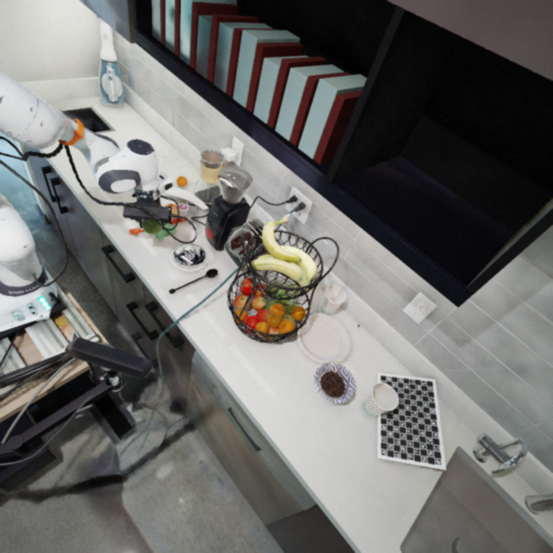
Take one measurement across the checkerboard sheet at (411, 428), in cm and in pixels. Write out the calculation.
Actual size ~ 29.7 cm
Edges: (411, 464), (412, 376)
Size in pixels = sqrt((412 - 411)**2 + (464 - 376)**2) = 88 px
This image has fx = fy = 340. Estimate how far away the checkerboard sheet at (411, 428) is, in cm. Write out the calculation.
Depth = focal length * actual size / size in pixels = 340 * 29.7 / 88 = 114.8 cm
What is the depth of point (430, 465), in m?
1.04
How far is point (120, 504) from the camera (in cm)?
152.7
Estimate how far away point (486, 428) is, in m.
1.17
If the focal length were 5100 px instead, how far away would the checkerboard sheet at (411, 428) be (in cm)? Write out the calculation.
Depth = focal length * actual size / size in pixels = 5100 * 29.7 / 88 = 1721.2 cm
